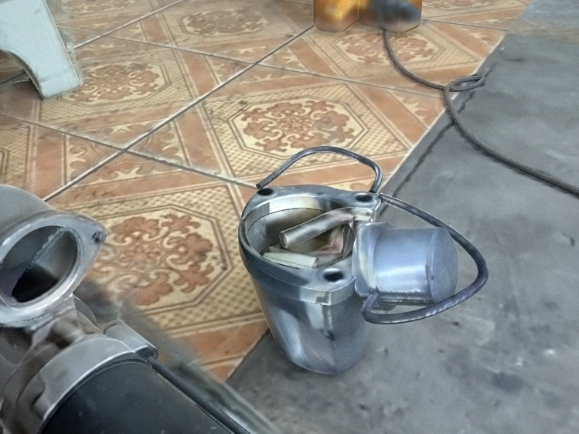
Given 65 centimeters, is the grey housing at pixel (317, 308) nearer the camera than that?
Yes

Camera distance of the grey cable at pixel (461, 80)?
90.0 centimeters from the camera.

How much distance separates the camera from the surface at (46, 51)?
86.9 centimeters from the camera.

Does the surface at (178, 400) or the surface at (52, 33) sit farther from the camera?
Looks like the surface at (52, 33).

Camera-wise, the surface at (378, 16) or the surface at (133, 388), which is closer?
Pretty sure it's the surface at (133, 388).

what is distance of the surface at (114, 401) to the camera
It's roughly 33.2 centimeters from the lens.

